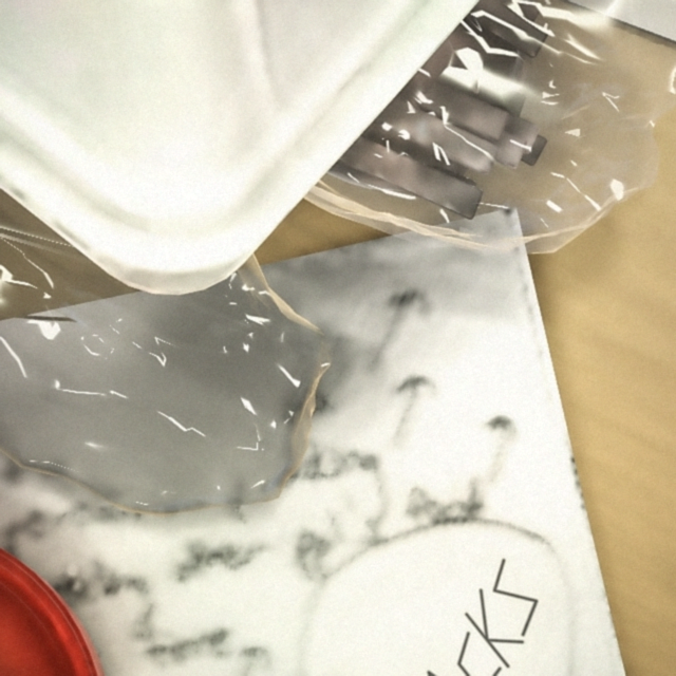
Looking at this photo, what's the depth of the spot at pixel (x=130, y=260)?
42.6 centimetres
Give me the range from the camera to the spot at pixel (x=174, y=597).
47.1 centimetres
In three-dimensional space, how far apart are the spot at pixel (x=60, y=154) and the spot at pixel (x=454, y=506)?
12.3 centimetres
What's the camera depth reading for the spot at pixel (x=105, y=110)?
41.8 centimetres
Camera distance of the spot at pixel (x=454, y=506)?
47.2 centimetres
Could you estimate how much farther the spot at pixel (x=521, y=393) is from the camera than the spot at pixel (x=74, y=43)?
6.4 centimetres
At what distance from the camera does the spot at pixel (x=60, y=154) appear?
42.5 centimetres
